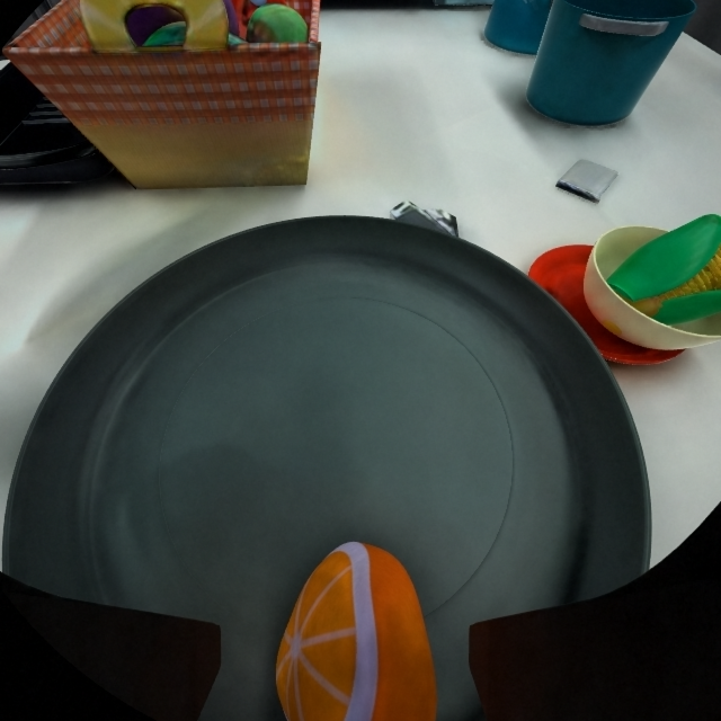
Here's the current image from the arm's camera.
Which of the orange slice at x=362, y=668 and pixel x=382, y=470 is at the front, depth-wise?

The orange slice at x=362, y=668

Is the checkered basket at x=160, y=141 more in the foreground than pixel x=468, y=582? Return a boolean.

False

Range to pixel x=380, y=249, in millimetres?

223 mm

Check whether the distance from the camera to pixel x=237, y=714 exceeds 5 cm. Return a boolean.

True

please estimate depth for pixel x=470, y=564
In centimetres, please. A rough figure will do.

14 cm

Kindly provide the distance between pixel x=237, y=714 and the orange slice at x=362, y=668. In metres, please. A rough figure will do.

0.06 m

